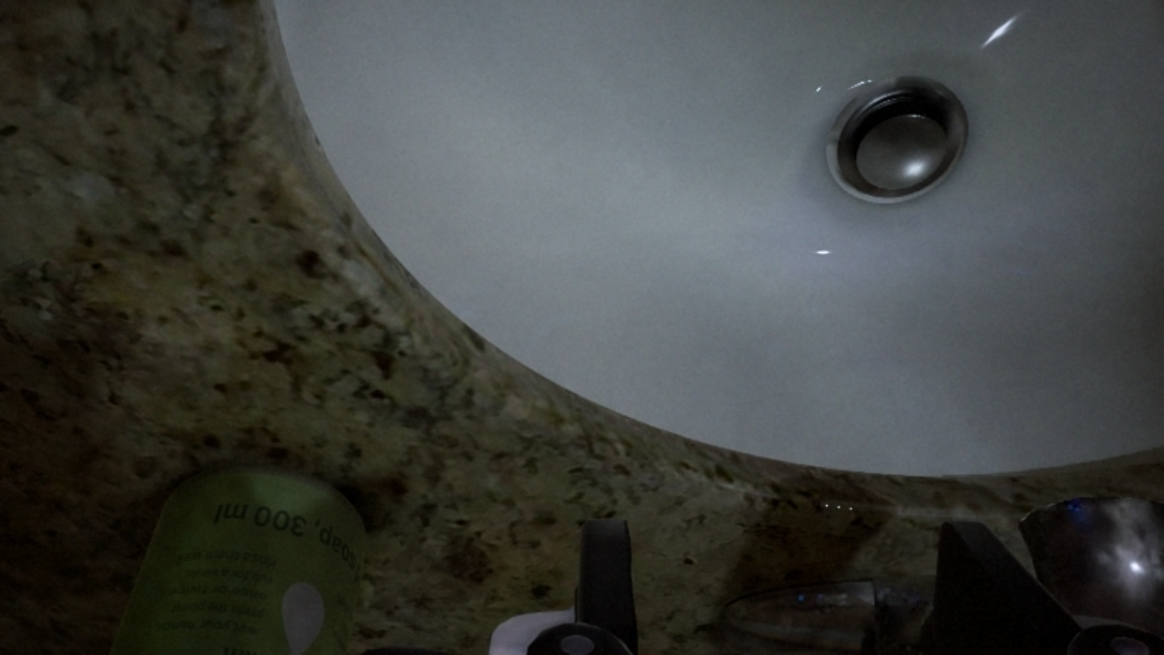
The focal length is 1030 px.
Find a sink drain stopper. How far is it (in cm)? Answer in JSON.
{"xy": [891, 137], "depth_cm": 41.6}
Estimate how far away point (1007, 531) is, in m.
0.356
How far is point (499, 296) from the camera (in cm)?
35.9
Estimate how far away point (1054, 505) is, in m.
0.263
